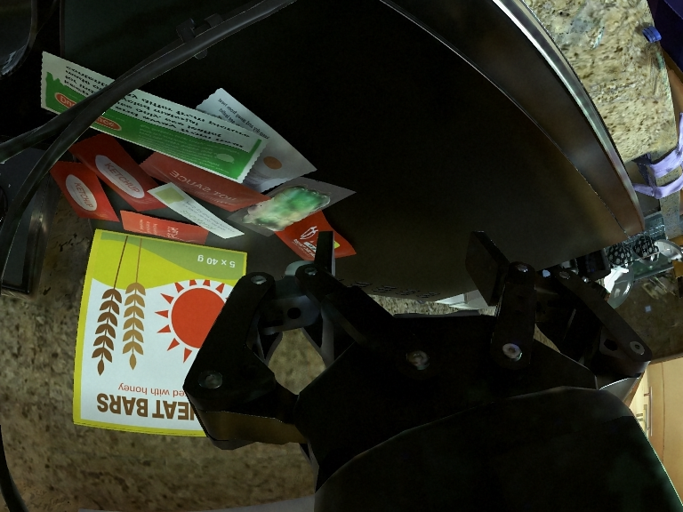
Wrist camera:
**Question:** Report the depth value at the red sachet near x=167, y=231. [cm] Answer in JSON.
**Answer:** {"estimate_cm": 22.2}

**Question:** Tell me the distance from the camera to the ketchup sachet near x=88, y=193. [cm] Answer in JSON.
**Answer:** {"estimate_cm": 16.3}

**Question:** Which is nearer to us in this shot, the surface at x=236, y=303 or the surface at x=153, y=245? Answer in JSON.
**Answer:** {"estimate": "surface at x=236, y=303"}

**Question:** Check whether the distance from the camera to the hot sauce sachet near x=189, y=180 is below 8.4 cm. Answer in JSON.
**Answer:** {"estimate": false}

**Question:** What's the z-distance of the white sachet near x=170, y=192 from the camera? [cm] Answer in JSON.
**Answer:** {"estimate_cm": 16.5}

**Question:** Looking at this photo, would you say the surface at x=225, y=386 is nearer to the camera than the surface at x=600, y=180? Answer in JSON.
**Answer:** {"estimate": true}

